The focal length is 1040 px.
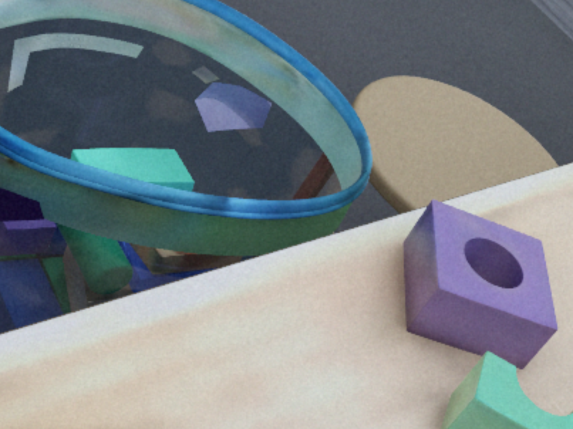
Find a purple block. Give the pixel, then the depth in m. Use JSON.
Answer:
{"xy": [467, 300], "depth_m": 0.545}

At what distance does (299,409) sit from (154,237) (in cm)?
20.7

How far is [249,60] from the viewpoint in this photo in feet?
2.744

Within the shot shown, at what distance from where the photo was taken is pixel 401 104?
4.479 ft

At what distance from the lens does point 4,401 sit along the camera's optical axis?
44.1 cm

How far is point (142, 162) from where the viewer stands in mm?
831

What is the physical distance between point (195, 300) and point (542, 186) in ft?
1.041

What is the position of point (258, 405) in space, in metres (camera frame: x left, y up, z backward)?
(0.013, -0.089, -0.488)

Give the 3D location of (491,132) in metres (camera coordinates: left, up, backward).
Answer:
(-0.281, 0.114, -1.412)

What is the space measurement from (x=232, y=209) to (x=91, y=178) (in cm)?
8.4

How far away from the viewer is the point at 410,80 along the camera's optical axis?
142.1 cm

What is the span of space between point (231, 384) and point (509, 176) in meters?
0.924

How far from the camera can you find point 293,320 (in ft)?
1.764

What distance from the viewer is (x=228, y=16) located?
82.3cm

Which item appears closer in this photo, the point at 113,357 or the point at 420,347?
the point at 113,357

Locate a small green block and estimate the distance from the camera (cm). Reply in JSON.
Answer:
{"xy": [496, 426], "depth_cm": 49.6}

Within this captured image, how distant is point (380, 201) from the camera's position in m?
2.404

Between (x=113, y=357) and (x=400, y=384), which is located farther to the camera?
(x=400, y=384)
